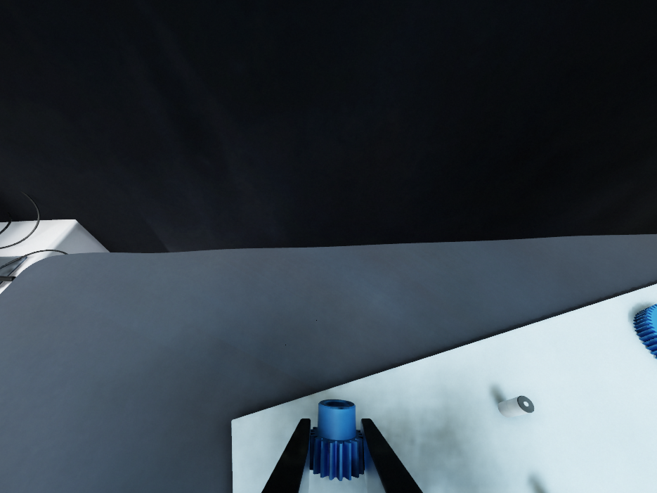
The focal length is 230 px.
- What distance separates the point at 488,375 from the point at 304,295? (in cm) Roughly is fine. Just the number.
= 13
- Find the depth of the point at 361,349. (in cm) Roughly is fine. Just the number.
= 16
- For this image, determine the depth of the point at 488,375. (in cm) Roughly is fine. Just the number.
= 15
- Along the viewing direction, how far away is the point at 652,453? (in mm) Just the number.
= 124
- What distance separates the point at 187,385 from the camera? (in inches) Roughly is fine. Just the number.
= 6
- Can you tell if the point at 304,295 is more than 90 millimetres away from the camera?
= yes
